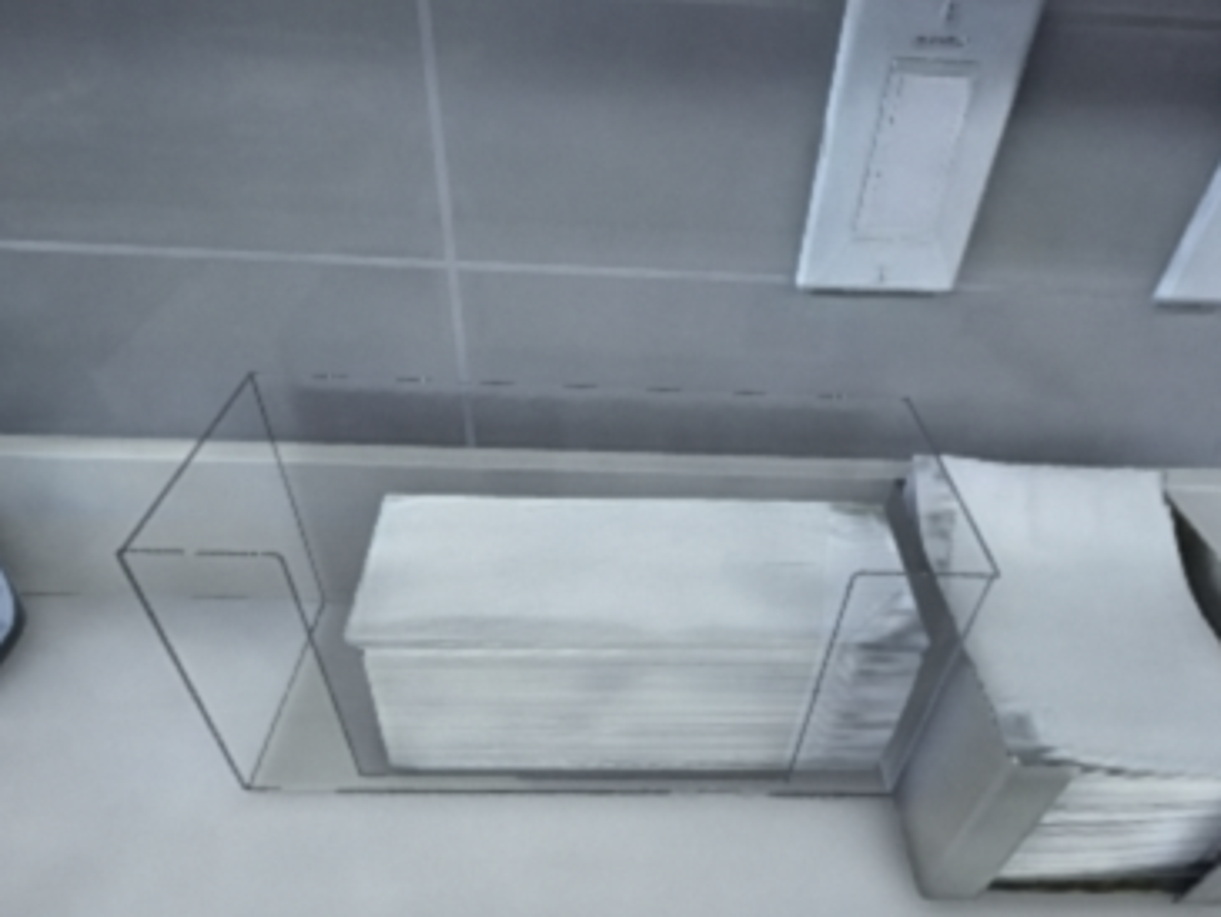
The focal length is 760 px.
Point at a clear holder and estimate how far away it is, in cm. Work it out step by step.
Position in the image: (232, 614)
Edges: (127, 575), (979, 608)
Size in pixels = √((979 − 127)² + (608 − 575)²) = 853 px
Actual size ≈ 30.3 cm
Depth = focal length × actual size / size in pixels = 760 × 30.3 / 853 = 27.0 cm
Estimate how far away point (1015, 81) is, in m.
0.28
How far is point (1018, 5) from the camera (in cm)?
26.6
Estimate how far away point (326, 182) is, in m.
0.30
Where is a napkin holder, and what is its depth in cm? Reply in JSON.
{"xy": [941, 808], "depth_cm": 31.0}
